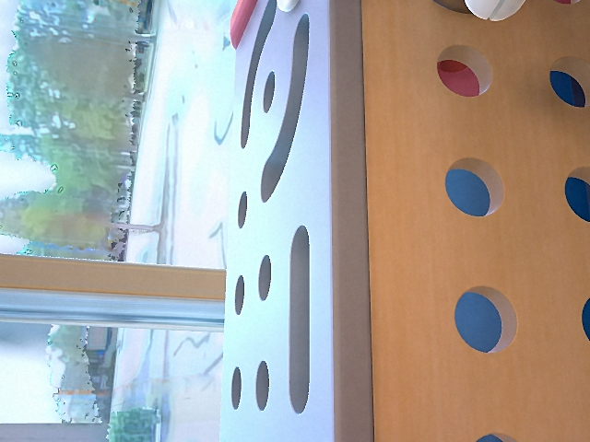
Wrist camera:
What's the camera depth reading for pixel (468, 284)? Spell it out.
one hundred fifty millimetres
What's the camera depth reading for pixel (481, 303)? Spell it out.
three hundred forty millimetres
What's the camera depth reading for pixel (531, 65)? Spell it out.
one hundred seventy-three millimetres
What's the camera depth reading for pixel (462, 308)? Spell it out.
three hundred fifty-seven millimetres
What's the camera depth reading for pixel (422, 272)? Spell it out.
one hundred forty-nine millimetres
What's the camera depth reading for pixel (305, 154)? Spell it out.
one hundred seventy-two millimetres
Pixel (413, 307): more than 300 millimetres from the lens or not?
no
